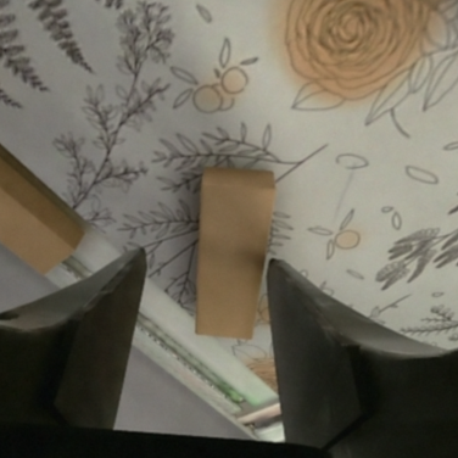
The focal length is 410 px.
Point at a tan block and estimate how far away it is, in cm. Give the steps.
Position in the image: (228, 214)
Edges: (198, 251), (265, 255)
Apparent size = √((265 - 198)² + (255 - 251)²) = 67 px
True size ≈ 2.5 cm
Distance from the camera = focal length · true size / apparent size = 410 · 2.5 / 67 = 15.3 cm
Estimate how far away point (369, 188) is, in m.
0.150
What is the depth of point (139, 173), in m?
0.157
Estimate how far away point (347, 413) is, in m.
0.072
